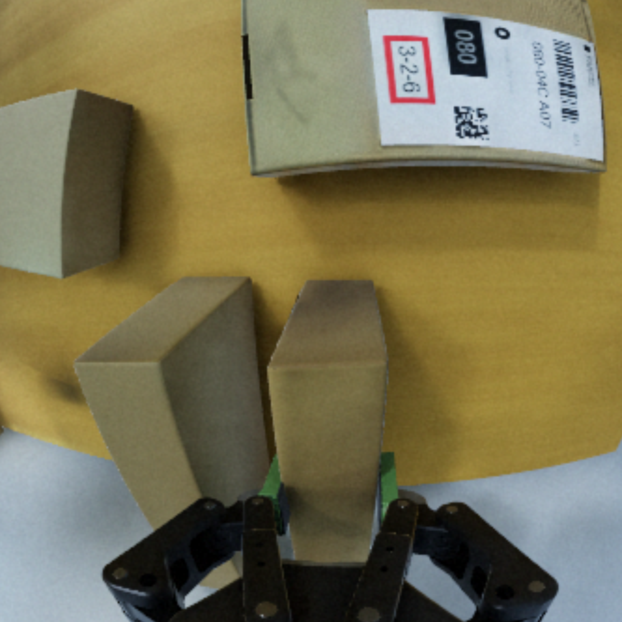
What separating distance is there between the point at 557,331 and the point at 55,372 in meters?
0.475

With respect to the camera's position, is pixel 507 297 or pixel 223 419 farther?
pixel 507 297

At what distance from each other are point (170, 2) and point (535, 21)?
239 millimetres

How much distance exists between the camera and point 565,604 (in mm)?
126

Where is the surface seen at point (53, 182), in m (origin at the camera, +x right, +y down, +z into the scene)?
(-0.155, -0.075, 0.150)

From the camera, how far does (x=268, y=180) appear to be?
0.657 feet

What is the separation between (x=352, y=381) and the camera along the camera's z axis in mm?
114

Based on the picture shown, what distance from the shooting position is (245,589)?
0.224 feet

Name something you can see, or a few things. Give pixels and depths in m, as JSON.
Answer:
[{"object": "brown box", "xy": [329, 432], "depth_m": 0.121}]

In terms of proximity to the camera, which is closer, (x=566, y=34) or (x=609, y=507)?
(x=566, y=34)

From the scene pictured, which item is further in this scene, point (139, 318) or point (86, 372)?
point (139, 318)

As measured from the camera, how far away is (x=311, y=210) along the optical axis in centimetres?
20.4

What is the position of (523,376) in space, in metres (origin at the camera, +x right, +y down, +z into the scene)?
(0.167, 0.052, 0.225)

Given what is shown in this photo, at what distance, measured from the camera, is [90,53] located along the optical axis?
17.5 centimetres

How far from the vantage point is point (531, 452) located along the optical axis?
25.2 cm

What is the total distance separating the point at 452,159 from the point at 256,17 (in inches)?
4.91

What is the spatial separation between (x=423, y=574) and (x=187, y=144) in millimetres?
351

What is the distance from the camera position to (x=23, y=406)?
324 millimetres
